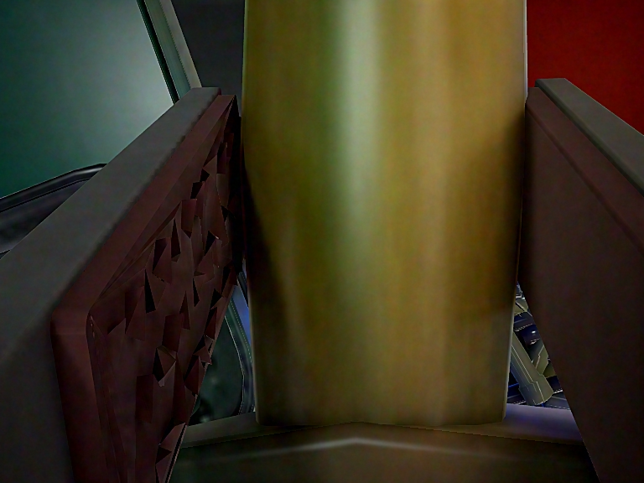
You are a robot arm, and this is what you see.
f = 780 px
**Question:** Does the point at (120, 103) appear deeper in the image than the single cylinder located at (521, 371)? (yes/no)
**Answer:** No

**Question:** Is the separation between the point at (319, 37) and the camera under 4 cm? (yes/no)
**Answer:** No

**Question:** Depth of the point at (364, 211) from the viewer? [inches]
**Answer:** Looks like 3 in.

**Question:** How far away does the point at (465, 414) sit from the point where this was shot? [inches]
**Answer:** About 3 in from the camera.

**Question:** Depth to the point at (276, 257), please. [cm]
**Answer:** Roughly 8 cm.

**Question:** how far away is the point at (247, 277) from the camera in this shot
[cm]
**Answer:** Around 8 cm.

